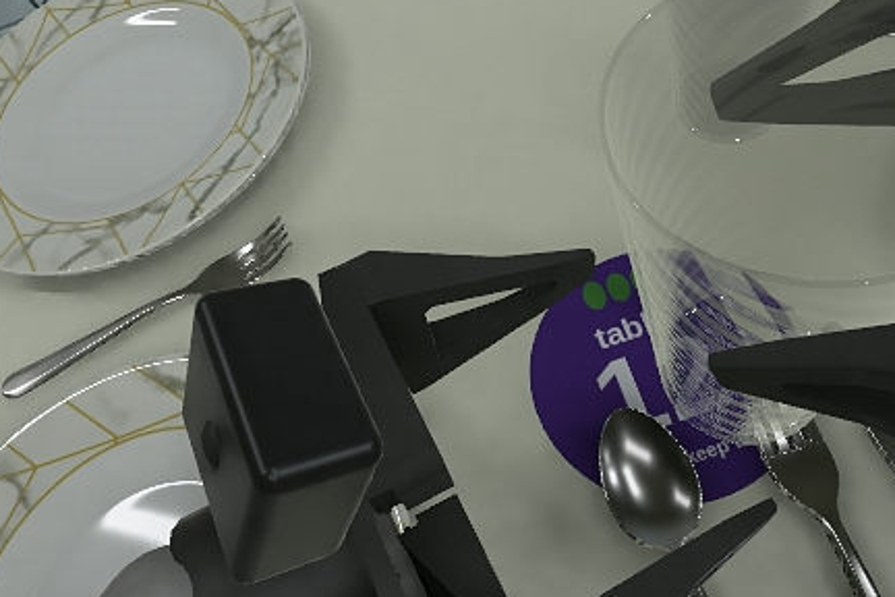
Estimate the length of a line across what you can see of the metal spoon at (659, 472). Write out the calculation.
Real size ≈ 3.9 cm
Opposite edges: (607, 499), (689, 458)
Apparent size = √((689 - 607)² + (499 - 458)²) = 92 px
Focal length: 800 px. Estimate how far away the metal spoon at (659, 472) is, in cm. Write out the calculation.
Distance = focal length × real size / apparent size = 800 × 3.9 / 92 = 33.9 cm
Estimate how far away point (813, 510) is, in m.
0.317
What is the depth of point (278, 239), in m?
0.454
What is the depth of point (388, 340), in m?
0.247
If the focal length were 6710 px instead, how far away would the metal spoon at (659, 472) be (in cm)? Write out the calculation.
Distance = focal length × real size / apparent size = 6710 × 3.9 / 92 = 284.4 cm
